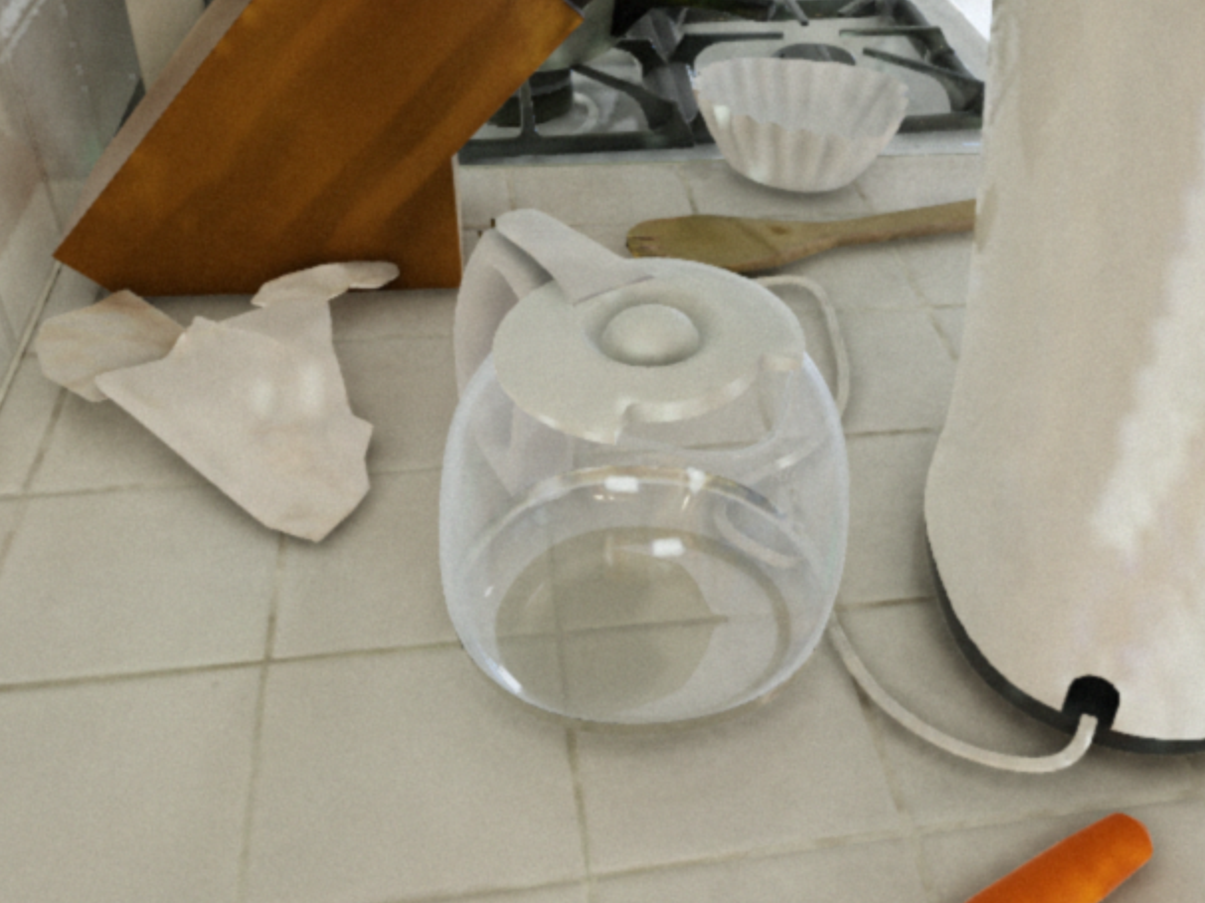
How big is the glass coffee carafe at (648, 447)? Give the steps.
Real span ≈ 16.7 cm
Opposite edges: (624, 735), (665, 258)
Apparent span = √((665 - 624)² + (735 - 258)²) = 479 px
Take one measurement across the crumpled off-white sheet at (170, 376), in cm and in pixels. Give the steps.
Real span ≈ 14.6 cm
Opposite edges: (39, 358), (347, 401)
Apparent span = √((347 - 39)² + (401 - 358)²) = 311 px
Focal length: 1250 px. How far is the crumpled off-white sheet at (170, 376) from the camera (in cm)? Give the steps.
Distance from the camera = focal length × real span / apparent span = 1250 × 14.6 / 311 = 58.7 cm
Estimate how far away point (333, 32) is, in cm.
59.6
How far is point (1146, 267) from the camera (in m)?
0.356
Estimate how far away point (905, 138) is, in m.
0.904
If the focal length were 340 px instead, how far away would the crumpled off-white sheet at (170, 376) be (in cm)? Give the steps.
Distance from the camera = focal length × real span / apparent span = 340 × 14.6 / 311 = 16.0 cm
